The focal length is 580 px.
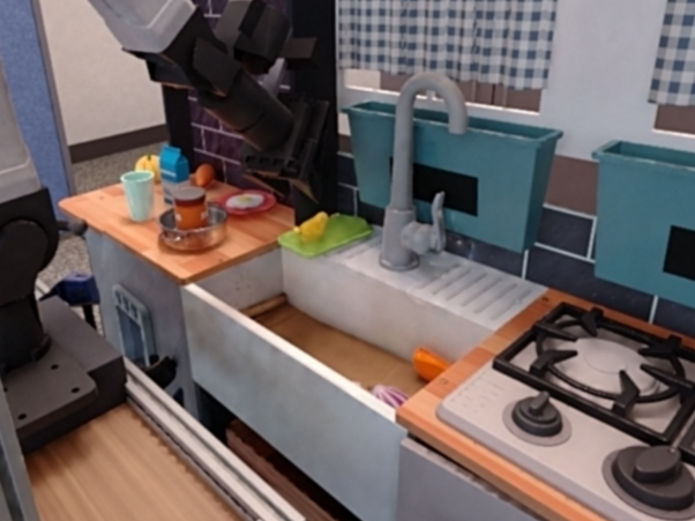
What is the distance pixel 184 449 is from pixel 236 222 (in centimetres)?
44.8

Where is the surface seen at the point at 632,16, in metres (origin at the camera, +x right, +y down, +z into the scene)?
(0.247, -0.216, 0.530)

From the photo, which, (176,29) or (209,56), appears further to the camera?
(209,56)

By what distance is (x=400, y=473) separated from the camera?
0.507 meters

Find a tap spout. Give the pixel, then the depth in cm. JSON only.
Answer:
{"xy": [401, 144], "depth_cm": 65.8}

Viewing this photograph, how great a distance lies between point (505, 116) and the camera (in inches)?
25.28

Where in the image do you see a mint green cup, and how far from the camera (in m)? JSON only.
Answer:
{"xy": [143, 208], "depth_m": 0.836}

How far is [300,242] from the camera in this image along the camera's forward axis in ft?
2.504

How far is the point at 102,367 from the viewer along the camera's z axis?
1.528ft

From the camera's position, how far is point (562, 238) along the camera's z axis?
65.1cm

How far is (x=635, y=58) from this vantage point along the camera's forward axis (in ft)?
1.775

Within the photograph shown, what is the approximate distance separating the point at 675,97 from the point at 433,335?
32.3 centimetres

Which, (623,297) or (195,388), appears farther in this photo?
(195,388)

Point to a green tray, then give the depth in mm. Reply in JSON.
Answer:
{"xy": [349, 230], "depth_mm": 796}

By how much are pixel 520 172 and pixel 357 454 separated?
1.041ft

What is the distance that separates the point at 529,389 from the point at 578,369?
0.050 metres

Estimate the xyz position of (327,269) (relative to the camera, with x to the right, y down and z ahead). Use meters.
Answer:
(-0.029, 0.010, 0.755)

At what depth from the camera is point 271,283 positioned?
2.673 feet

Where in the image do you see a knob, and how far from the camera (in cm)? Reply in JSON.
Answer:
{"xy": [662, 491], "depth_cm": 41.0}

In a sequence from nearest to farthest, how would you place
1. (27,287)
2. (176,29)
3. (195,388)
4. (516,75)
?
(27,287), (176,29), (516,75), (195,388)

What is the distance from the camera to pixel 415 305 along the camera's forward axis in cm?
67.2
